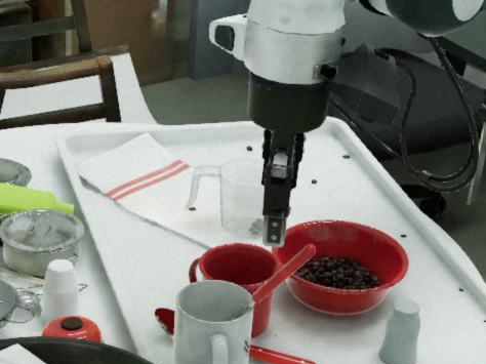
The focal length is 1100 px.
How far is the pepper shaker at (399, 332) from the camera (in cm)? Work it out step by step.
Physical span: about 3.7 cm
Edges: (385, 329), (418, 337)
Span in pixels = sqrt((418 - 385)^2 + (337 - 329)^2) = 34 px
Depth = focal length * physical span / span in pixels = 1100 * 3.7 / 34 = 119.7 cm
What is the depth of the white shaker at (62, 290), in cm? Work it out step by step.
Physical span: about 3.9 cm
Edges: (43, 292), (78, 290)
Span in pixels = sqrt((78 - 43)^2 + (292 - 290)^2) = 35 px
Depth = focal length * physical span / span in pixels = 1100 * 3.9 / 35 = 122.6 cm
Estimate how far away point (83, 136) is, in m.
1.601
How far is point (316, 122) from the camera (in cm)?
102.1
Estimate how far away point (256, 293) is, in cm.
112.4
